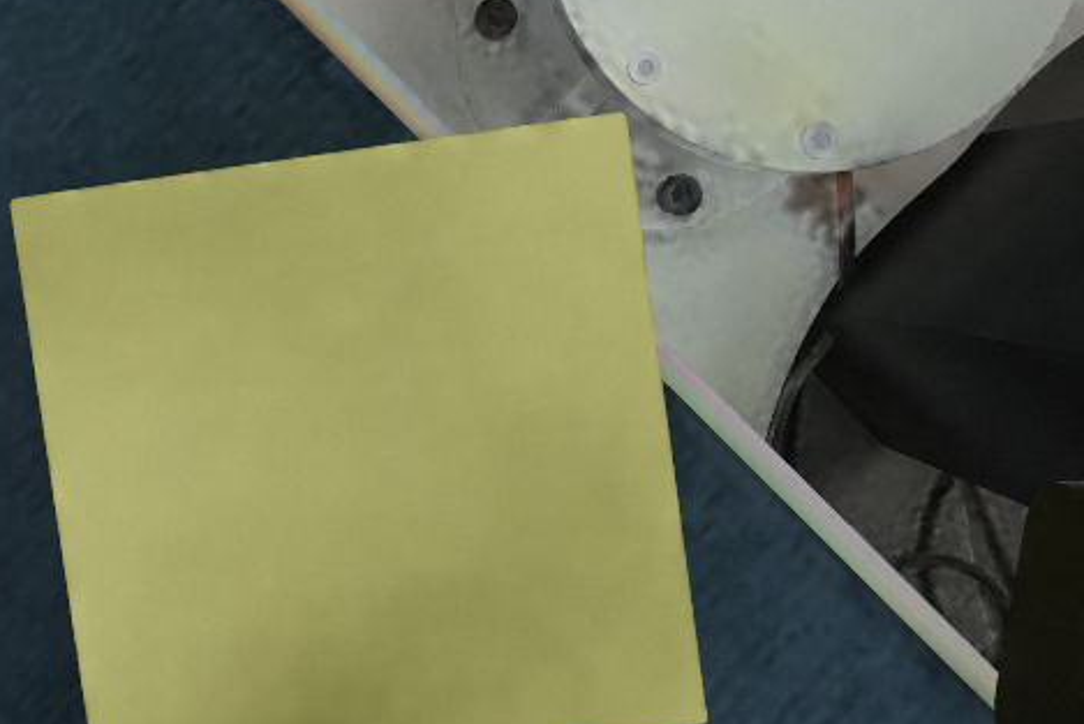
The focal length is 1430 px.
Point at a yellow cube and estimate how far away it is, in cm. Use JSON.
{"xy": [417, 491], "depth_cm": 16.0}
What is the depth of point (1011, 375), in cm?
58.0
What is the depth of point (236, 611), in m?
0.161
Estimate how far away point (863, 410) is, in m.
0.906
